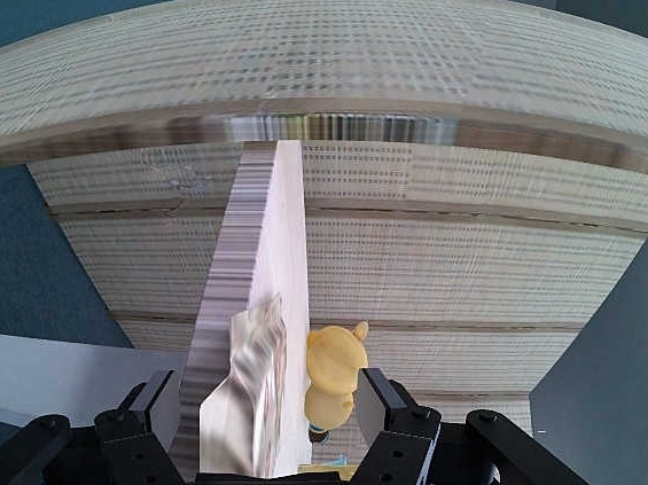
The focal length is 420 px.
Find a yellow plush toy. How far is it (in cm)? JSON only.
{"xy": [328, 357], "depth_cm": 69.7}
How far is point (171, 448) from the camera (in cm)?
16.3
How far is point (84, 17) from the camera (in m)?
1.082
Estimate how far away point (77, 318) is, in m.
1.252
